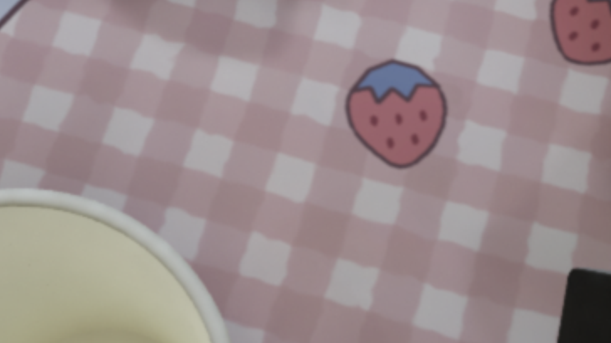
What's the left-right separation from the fingertips to the point at [156, 258]?
left: 0.019 metres
What is the depth gap between the gripper fingertips and the point at [156, 258], along the approach direction only?
~0.013 metres
